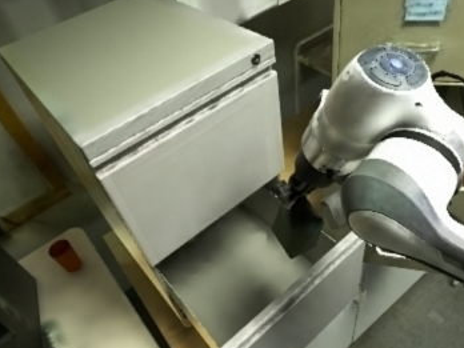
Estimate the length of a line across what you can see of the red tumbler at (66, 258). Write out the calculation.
True size ≈ 13.2 cm
Endpoints: (55, 242), (75, 271)
Size in the image = sqrt((75 - 55)^2 + (271 - 242)^2) = 35 px
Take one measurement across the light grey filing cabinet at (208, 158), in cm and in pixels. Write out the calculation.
True size ≈ 89.2 cm
Endpoints: (107, 4), (321, 331)
Size in the image = sqrt((321 - 107)^2 + (331 - 4)^2) = 391 px
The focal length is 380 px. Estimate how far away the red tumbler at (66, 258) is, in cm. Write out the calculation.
Distance = focal length * true size / size in the image = 380 * 13.2 / 35 = 143.3 cm
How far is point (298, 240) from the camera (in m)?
0.73
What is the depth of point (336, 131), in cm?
44.6
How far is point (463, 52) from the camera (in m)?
0.86
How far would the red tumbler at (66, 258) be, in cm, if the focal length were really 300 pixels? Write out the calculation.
Distance = focal length * true size / size in the image = 300 * 13.2 / 35 = 113.1 cm
